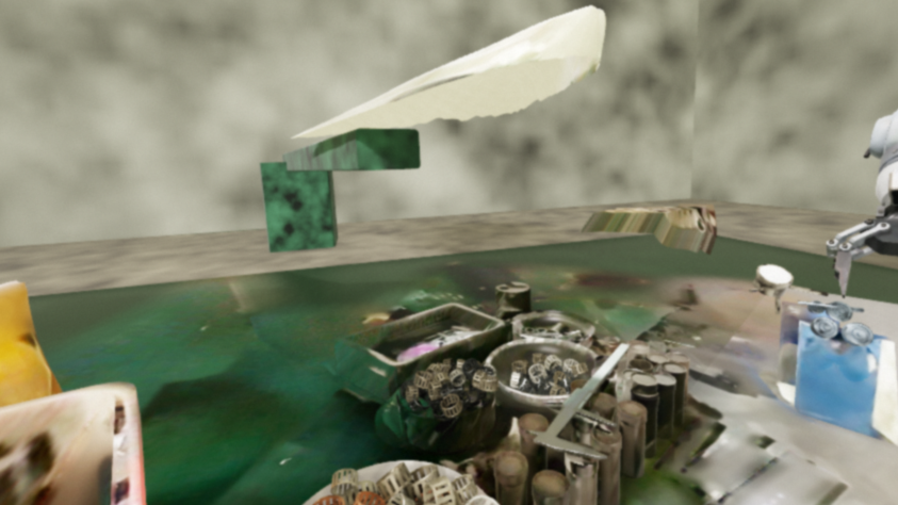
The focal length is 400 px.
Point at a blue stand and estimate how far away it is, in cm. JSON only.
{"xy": [830, 388], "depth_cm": 66.6}
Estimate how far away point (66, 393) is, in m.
0.254
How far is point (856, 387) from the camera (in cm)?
64.5
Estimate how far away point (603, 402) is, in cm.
58.8
